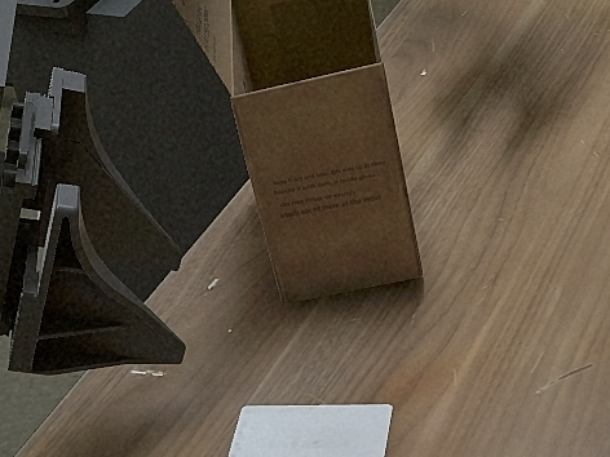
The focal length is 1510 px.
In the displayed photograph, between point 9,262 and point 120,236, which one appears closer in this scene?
point 9,262

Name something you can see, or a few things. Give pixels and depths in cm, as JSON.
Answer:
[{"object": "cardboard packing box", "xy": [337, 132], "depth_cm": 86.1}, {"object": "white card", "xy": [363, 433], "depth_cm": 82.5}]

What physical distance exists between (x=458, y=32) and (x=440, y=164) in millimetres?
186

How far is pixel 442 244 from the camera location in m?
0.96

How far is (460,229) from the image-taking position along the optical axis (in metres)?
0.97

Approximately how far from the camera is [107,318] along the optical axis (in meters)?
0.75

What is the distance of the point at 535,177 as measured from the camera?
3.285 feet

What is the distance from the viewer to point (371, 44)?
1000 mm

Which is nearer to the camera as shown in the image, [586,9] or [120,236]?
[120,236]

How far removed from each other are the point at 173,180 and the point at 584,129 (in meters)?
0.48

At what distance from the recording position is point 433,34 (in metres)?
1.18

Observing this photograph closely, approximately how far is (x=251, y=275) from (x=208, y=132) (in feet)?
1.65

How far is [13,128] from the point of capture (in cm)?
74.2

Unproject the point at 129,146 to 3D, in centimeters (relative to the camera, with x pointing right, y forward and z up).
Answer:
(-15.8, 138.0, 7.4)

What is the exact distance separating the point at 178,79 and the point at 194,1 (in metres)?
0.53

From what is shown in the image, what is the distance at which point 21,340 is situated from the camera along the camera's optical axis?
726mm

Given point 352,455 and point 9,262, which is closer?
point 9,262

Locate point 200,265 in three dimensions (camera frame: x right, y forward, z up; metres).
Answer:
(-0.066, 0.979, -0.024)
